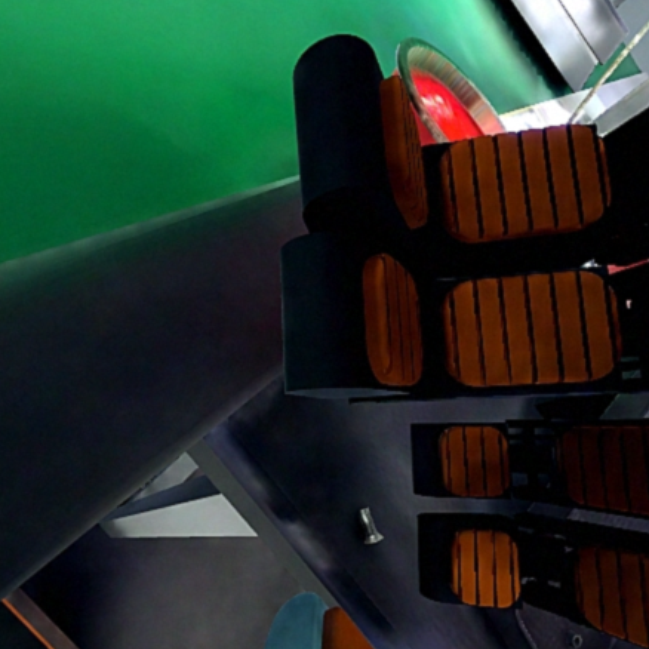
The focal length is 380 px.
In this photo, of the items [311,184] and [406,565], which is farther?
[406,565]

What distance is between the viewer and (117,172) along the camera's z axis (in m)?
0.150

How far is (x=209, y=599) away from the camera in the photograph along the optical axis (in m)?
0.709

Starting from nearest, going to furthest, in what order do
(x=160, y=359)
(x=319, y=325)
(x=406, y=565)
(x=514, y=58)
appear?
(x=319, y=325) → (x=160, y=359) → (x=406, y=565) → (x=514, y=58)

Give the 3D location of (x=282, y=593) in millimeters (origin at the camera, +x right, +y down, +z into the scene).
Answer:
(-103, 642, 808)

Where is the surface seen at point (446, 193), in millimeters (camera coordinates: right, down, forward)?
(19, -21, 70)

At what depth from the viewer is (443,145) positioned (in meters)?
0.075

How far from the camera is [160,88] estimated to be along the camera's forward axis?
0.620 feet

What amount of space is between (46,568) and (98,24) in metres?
0.804

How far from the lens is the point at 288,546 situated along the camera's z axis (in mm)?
136

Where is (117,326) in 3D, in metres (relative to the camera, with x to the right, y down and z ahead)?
(-0.052, 0.001, 0.089)

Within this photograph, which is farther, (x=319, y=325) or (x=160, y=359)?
(x=160, y=359)

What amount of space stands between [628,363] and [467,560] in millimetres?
56

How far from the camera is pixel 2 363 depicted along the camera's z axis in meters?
0.070

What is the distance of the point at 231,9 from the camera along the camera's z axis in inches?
10.21

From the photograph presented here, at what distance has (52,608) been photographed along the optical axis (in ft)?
1.811

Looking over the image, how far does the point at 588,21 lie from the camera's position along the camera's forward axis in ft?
2.598

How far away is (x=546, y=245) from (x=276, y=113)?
0.685ft

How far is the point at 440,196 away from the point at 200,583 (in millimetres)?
911

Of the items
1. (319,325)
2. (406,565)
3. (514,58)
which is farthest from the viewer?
(514,58)

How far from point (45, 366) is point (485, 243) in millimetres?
90

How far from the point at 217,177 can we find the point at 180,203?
2.9cm

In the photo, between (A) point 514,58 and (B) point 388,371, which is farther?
(A) point 514,58
